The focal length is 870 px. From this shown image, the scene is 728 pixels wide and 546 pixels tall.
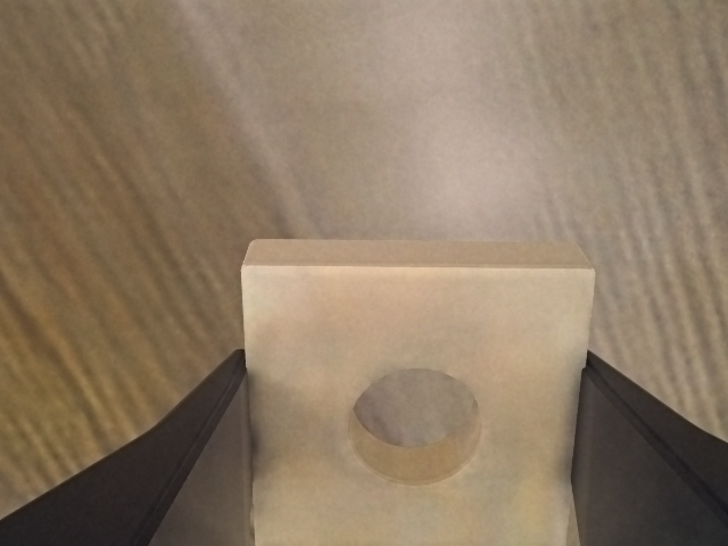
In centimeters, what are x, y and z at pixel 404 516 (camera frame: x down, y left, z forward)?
(3.3, -0.5, 11.6)

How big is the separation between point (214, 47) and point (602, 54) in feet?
0.238

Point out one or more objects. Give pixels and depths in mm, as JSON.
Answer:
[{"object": "larger wooden block", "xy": [315, 496], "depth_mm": 115}]

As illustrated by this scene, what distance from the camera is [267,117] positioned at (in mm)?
168

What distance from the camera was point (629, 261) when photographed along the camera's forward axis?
0.176m

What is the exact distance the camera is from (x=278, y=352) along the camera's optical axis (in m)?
0.107

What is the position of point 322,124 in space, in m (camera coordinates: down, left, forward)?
(-0.029, 0.008, 0.168)

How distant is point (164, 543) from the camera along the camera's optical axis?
0.235ft

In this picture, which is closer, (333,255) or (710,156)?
(333,255)

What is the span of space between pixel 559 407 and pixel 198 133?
94mm

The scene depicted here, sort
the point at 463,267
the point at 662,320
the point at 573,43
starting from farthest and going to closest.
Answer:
1. the point at 662,320
2. the point at 573,43
3. the point at 463,267

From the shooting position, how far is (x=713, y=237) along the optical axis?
0.173 m

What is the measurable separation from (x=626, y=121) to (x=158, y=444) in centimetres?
11.6

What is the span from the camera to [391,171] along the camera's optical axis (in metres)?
0.171

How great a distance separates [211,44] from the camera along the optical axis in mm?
163

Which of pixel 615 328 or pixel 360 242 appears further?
pixel 615 328

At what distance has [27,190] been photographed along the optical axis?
17.6 cm
